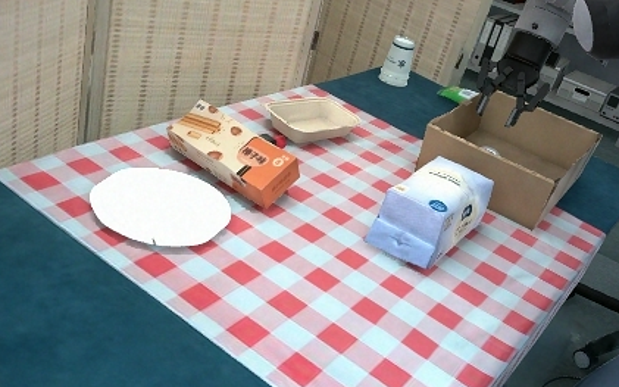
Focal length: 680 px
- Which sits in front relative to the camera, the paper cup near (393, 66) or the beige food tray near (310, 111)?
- The beige food tray
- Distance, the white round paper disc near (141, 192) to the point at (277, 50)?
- 0.62 meters
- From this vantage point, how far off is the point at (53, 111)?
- 1.23 meters
